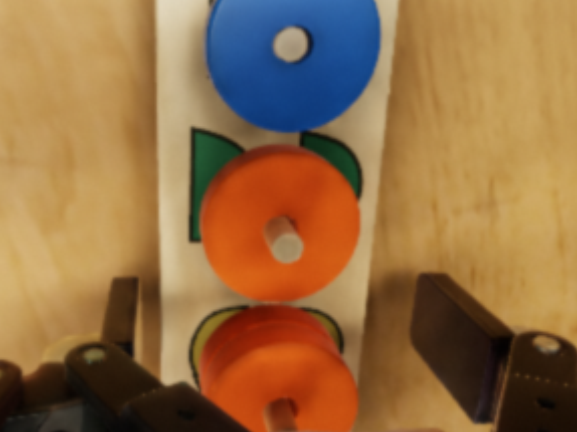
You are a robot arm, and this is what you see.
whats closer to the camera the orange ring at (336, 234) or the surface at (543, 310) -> orange ring at (336, 234)
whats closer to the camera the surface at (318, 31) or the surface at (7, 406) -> surface at (7, 406)
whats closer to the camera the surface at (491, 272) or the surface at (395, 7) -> surface at (395, 7)
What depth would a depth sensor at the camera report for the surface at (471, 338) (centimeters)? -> 14
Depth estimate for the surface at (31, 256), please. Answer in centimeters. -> 15
